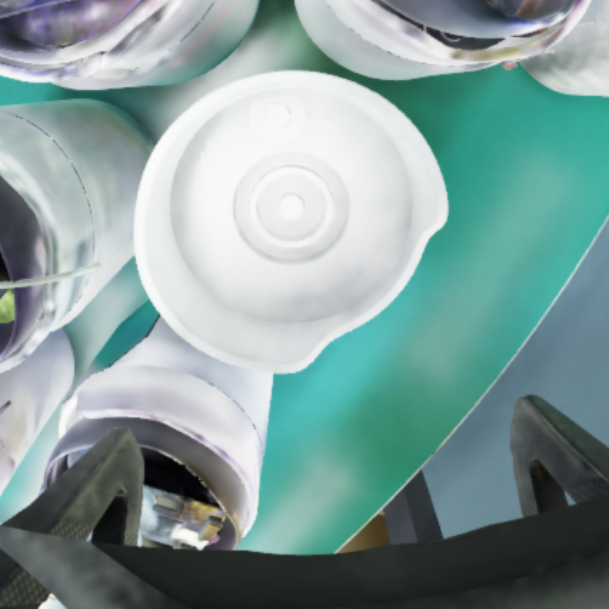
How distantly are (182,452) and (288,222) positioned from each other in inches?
3.25

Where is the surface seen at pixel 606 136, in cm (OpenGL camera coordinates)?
(17.7, 9.3, -22.1)

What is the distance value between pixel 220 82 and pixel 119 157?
0.226ft

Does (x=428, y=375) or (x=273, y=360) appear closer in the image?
(x=273, y=360)

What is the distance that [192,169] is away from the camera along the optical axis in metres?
0.139

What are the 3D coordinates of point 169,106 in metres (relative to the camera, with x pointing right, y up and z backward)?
(-0.066, 0.097, -0.209)

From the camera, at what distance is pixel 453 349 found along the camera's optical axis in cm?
27.4

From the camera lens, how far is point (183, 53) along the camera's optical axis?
0.132 meters

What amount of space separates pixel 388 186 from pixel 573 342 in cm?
127.2

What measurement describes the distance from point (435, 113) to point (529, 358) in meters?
1.142

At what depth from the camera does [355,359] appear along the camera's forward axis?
27.4 centimetres

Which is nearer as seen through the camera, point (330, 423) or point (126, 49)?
point (126, 49)

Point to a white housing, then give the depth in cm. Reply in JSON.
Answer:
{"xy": [279, 218], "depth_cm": 15.5}

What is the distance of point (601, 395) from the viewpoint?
126.6 centimetres

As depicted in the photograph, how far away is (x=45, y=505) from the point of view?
72mm

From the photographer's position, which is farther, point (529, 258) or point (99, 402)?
point (529, 258)

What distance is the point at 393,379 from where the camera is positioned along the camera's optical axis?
0.281m

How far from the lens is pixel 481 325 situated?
0.268 meters
